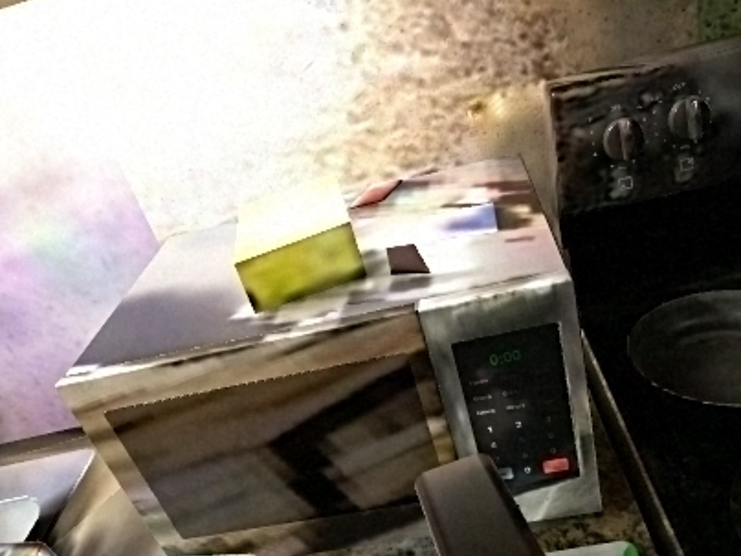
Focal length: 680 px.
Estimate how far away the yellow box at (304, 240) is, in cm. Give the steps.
Real size ≈ 11.0 cm
Opposite edges: (234, 265), (351, 224)
Size in the image = √((351 - 234)² + (265 - 224)²) = 124 px
Depth = focal length · real size / size in the image = 680 · 11.0 / 124 = 60.3 cm
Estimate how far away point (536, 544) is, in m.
0.222
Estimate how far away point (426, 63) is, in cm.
82.4
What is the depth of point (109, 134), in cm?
86.7
